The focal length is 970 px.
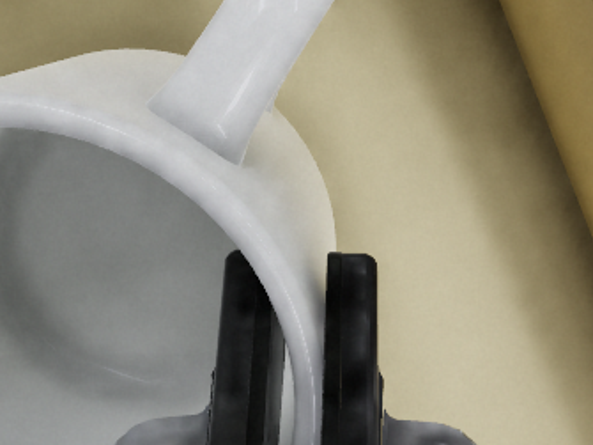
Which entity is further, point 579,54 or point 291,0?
point 579,54

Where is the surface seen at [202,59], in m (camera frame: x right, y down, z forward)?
(-0.012, -0.021, 0.124)

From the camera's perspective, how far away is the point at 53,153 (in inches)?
7.94

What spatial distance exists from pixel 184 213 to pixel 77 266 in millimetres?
26

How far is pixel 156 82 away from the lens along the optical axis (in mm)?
147

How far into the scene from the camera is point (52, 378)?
20.6 centimetres

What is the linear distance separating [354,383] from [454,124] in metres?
0.115

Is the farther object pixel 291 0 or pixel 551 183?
pixel 551 183

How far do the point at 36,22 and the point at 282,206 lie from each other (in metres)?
0.107

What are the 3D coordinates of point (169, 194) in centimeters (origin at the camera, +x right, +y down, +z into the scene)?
(-2.6, -0.6, 20.3)

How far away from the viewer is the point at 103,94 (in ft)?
0.411

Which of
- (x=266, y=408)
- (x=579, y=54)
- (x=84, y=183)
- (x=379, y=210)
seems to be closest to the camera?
(x=266, y=408)

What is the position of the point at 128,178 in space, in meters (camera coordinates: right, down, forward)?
(-0.034, -0.009, 0.203)

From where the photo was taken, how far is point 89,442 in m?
0.189

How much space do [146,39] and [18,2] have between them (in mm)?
28

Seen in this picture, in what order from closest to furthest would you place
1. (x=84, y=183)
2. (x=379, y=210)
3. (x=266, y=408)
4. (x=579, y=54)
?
(x=266, y=408)
(x=579, y=54)
(x=84, y=183)
(x=379, y=210)

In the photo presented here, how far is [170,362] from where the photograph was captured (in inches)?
8.32

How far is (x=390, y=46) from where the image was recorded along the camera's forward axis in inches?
8.47

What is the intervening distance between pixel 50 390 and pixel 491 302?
0.101 m

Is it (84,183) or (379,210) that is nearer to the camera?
(84,183)

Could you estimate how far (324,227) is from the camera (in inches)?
6.57

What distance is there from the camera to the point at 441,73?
0.709 ft

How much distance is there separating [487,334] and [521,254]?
21mm
